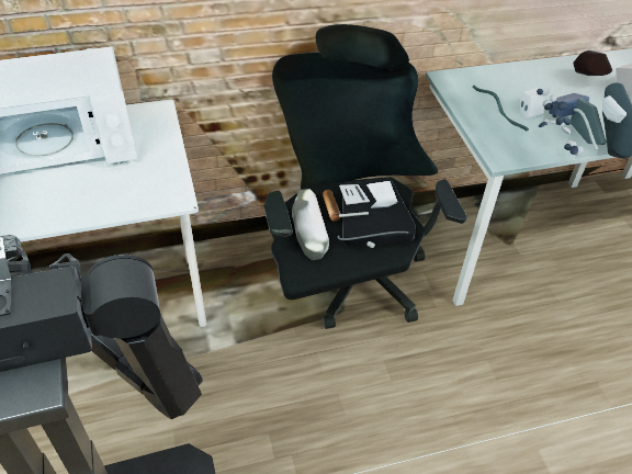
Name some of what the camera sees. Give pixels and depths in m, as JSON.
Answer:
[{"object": "black bag", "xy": [369, 228], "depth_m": 2.320}, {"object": "pale leaflet", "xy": [385, 200], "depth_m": 2.415}, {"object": "turntable plate", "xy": [19, 139], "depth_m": 2.134}, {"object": "white card", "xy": [348, 191], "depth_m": 2.446}]

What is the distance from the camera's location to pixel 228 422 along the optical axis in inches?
92.21

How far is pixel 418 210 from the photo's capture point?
3.140m

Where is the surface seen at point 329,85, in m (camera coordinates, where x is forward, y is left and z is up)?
(2.376, -0.051, 0.556)

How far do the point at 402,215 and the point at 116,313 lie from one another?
140.6 cm

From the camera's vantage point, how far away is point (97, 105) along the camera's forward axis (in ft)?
6.452

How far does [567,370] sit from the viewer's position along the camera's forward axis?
8.305 ft

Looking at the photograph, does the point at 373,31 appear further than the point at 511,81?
No

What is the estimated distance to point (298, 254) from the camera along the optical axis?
7.524 feet

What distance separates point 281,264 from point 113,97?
0.767 m

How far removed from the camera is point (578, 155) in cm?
226.5

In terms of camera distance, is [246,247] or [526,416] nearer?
[526,416]

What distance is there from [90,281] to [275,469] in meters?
1.299

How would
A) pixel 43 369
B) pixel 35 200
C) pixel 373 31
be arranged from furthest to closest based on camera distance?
1. pixel 373 31
2. pixel 35 200
3. pixel 43 369

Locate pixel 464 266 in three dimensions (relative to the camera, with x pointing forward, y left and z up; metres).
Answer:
(2.582, -0.595, -0.116)

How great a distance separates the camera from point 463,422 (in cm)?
236.4

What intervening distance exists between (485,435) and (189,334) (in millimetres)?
1196

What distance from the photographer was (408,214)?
237.6 cm
